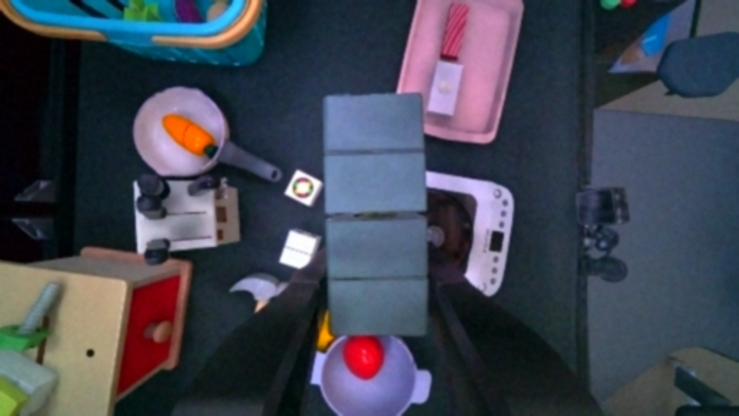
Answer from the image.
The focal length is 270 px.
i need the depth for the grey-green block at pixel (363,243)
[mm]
98 mm
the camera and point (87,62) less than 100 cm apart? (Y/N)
Y
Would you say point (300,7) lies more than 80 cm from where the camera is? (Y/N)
N
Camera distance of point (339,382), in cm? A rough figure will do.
37 cm
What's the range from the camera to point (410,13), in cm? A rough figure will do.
40 cm
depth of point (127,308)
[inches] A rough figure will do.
11 in
